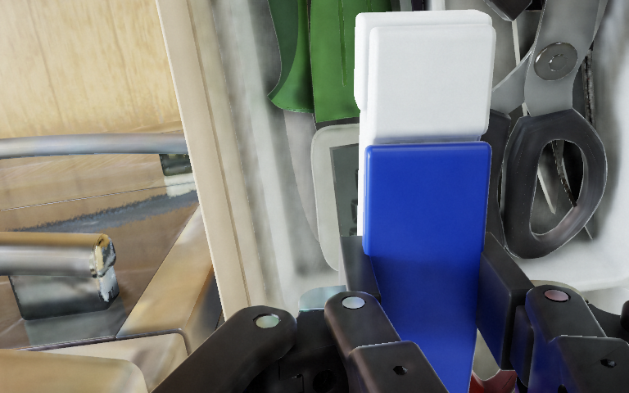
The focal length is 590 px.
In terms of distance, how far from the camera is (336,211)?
31.5 cm

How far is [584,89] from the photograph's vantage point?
302mm

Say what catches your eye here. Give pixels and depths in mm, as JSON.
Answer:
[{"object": "black handled shears", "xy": [559, 20], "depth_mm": 256}, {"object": "open drawer", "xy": [197, 51], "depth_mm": 223}]

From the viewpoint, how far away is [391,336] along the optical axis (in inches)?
4.39

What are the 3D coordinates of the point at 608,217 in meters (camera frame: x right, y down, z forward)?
(0.158, 0.011, 0.316)

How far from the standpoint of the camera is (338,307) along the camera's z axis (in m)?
0.122

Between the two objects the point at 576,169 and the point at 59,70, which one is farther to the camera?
the point at 59,70

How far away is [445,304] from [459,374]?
2.3 centimetres

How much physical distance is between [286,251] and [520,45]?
0.159 meters

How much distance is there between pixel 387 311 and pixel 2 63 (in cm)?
109.2

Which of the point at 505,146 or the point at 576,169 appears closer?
the point at 505,146

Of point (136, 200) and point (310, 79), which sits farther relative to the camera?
point (136, 200)

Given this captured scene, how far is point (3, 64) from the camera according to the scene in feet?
3.432

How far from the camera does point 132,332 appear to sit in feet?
0.982

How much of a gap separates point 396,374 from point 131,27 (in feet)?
3.411

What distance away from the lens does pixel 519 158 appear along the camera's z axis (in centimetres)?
29.2

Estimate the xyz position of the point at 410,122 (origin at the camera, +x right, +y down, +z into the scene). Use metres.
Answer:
(0.024, -0.018, 0.145)

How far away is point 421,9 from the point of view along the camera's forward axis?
260mm
